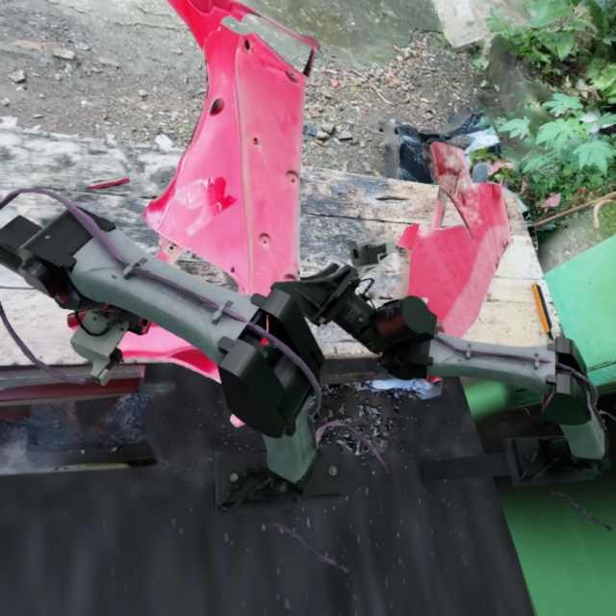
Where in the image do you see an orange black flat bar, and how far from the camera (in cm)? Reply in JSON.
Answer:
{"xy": [539, 296], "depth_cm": 114.8}

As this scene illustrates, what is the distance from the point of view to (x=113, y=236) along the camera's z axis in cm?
43.0

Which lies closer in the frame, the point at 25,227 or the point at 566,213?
the point at 25,227

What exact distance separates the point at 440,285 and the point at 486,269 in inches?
5.59

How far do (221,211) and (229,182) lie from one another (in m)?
0.044

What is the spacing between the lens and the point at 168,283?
0.395 m

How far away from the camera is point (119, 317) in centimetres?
59.6

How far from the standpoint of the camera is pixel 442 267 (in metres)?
1.000

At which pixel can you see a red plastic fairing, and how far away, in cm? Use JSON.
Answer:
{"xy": [453, 274], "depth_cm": 100.0}

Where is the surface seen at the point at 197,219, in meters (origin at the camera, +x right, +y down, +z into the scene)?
(-0.166, -0.133, 0.673)

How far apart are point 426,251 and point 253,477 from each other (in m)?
0.609

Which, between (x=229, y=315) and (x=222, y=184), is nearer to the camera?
(x=229, y=315)

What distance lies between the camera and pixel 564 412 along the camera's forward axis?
0.677 m

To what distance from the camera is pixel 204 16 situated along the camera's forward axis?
615 millimetres

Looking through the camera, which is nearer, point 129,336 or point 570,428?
point 129,336

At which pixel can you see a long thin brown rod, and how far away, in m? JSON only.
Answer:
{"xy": [547, 221], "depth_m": 1.775}

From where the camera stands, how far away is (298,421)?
1.578ft

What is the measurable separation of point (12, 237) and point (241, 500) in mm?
487

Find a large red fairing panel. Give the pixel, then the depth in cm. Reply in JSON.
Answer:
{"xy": [251, 231], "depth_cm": 66.7}

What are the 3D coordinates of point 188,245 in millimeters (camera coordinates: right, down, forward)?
(-183, -95, 681)

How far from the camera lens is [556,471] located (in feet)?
3.119
